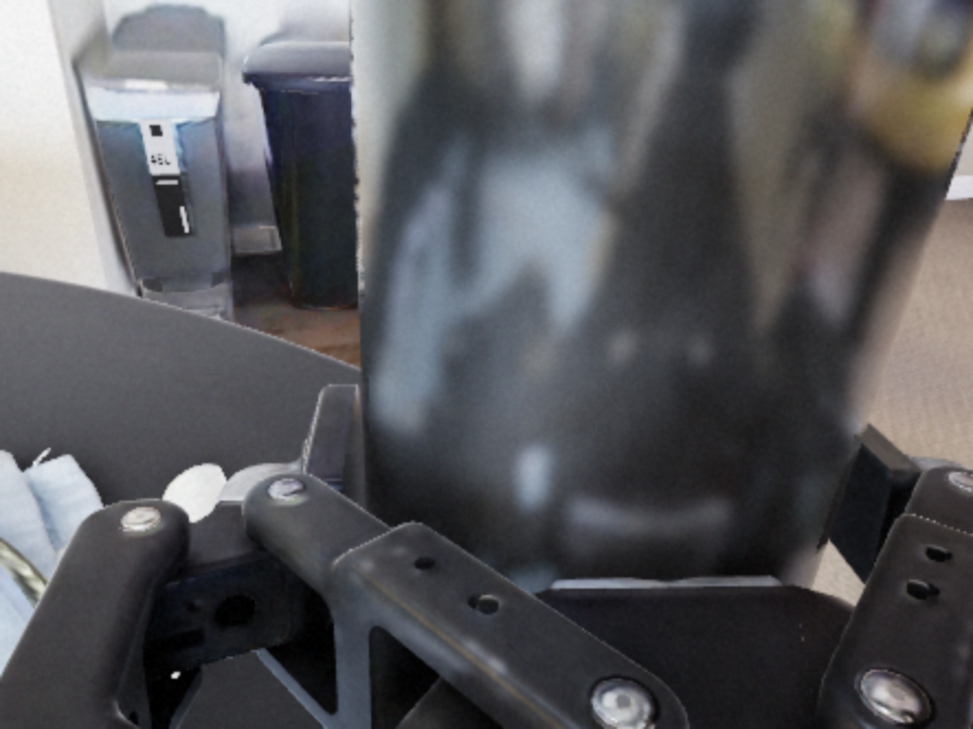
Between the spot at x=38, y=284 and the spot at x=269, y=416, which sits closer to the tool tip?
That's the spot at x=269, y=416.
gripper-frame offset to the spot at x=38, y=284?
Shift 19.7 cm left, 2.6 cm down and 18.0 cm forward.
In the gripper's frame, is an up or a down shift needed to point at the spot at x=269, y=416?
To aim directly at the spot at x=269, y=416, the end effector must shift, in its own frame, down.
